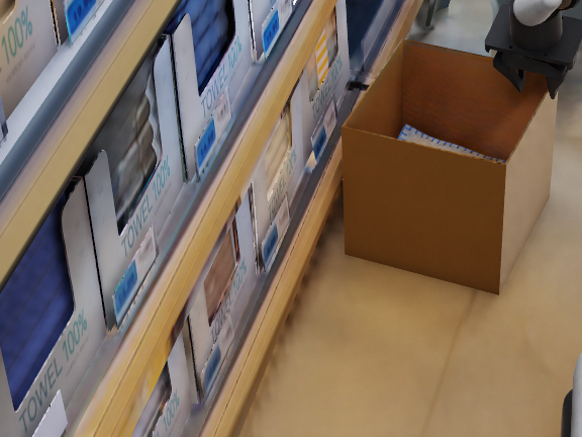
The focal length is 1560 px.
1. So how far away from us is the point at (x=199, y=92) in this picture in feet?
Looks like 4.7 feet.
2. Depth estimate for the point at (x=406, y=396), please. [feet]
That's 5.8 feet.
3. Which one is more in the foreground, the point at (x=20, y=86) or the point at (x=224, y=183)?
The point at (x=20, y=86), I think.
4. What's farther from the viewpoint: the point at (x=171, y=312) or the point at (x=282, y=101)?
The point at (x=282, y=101) is more distant.
